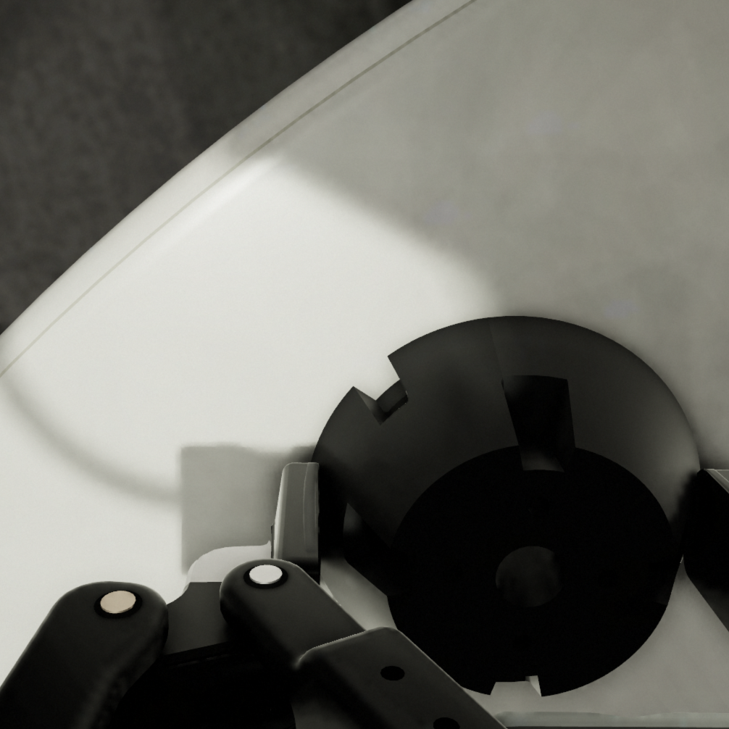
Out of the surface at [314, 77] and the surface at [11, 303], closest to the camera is the surface at [314, 77].
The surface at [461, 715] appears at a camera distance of 8.5 cm.
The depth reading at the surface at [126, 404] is 15.7 cm.
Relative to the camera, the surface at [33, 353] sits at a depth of 15.3 cm.
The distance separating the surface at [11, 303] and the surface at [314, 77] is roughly 120.1 cm.
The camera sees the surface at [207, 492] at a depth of 16.3 cm.
